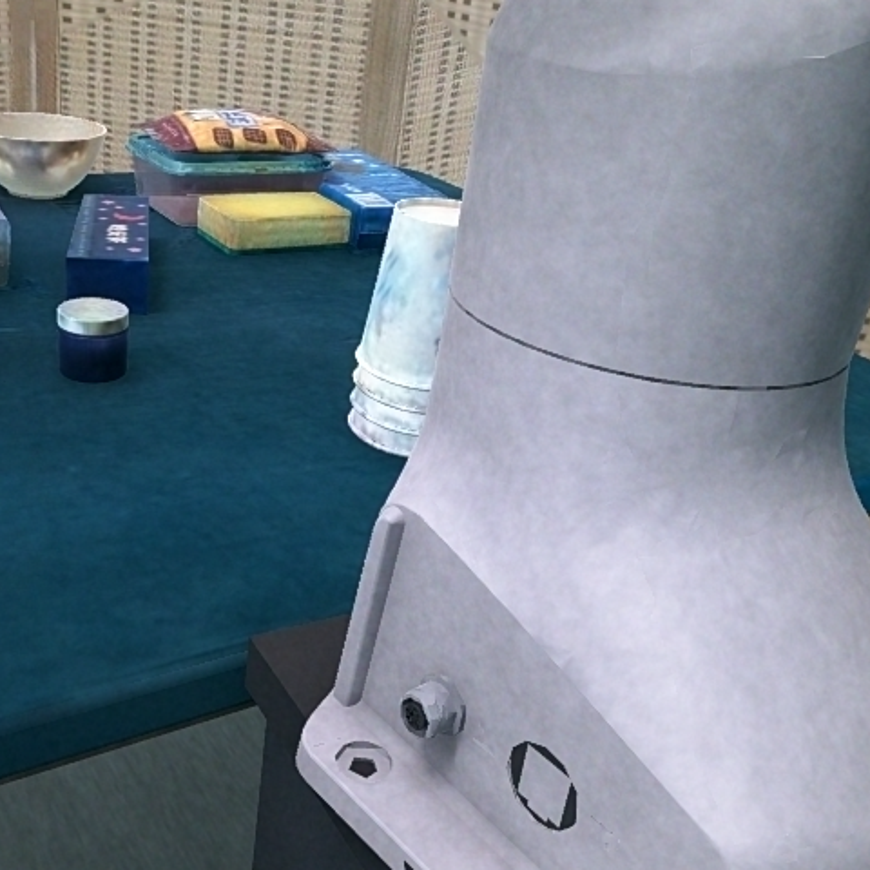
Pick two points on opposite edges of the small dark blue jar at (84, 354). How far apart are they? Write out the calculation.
True size ~ 3.8 cm
Opposite edges: (58, 354), (128, 354)
Size in the image = 128 - 58 = 70 px
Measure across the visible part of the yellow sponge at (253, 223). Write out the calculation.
True size ~ 12.4 cm
Opposite edges: (197, 226), (349, 220)
Size in the image = sqrt((349 - 197)**2 + (226 - 220)**2) = 152 px
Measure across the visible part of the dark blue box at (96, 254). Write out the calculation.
True size ~ 5.1 cm
Opposite edges: (67, 254), (148, 254)
Size in the image = 148 - 67 = 81 px
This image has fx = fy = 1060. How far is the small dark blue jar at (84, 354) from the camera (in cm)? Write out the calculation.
Distance from the camera = focal length * true size / size in the image = 1060 * 3.8 / 70 = 57.5 cm
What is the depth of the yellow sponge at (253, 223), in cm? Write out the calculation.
Distance from the camera = focal length * true size / size in the image = 1060 * 12.4 / 152 = 86.5 cm
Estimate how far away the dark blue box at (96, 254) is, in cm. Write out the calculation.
Distance from the camera = focal length * true size / size in the image = 1060 * 5.1 / 81 = 66.7 cm
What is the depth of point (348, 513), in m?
0.487
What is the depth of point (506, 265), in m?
0.264
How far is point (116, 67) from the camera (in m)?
1.425
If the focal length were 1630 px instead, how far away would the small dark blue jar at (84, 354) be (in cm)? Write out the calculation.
Distance from the camera = focal length * true size / size in the image = 1630 * 3.8 / 70 = 88.5 cm
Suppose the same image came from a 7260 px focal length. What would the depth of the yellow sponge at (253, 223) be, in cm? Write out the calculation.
Distance from the camera = focal length * true size / size in the image = 7260 * 12.4 / 152 = 592.3 cm
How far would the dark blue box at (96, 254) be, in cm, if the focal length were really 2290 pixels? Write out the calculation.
Distance from the camera = focal length * true size / size in the image = 2290 * 5.1 / 81 = 144.2 cm
